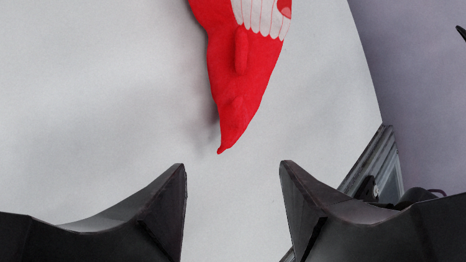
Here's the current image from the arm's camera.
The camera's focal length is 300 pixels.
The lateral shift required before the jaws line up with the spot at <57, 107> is 5 in to the left.
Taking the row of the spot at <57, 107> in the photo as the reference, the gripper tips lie below it.
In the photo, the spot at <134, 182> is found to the left of the gripper.
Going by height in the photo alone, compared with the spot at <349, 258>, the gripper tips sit higher.
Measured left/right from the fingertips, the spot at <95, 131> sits 4 in to the left.
